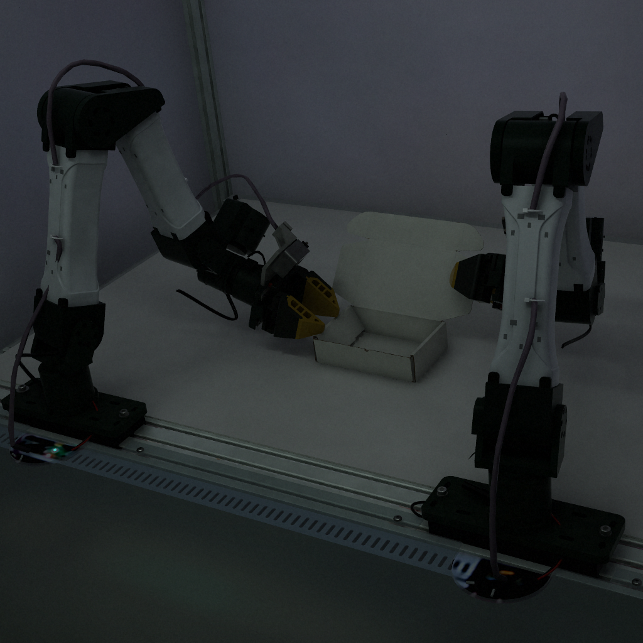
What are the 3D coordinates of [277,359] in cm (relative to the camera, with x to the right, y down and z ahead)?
(-6.1, 5.3, 151.3)

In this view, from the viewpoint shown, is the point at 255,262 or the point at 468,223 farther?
the point at 468,223

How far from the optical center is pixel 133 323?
1662 mm

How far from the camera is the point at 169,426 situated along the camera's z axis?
1393 mm

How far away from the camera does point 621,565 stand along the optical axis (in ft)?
3.52

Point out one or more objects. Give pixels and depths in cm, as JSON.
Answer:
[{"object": "white cardboard box", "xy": [368, 335], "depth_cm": 154.4}]

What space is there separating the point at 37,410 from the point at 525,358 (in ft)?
2.24

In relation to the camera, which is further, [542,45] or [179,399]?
[542,45]

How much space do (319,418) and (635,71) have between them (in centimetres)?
75.2

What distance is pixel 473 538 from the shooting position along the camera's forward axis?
3.675ft

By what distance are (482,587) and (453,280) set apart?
465 mm

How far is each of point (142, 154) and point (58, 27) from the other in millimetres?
484

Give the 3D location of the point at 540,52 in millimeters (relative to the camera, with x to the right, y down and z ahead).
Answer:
(346, -425, 1715)

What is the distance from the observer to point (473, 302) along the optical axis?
1607 millimetres

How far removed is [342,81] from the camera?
192.0 centimetres

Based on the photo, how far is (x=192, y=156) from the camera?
207.6cm

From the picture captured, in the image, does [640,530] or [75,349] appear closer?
[640,530]

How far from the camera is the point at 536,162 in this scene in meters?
1.05
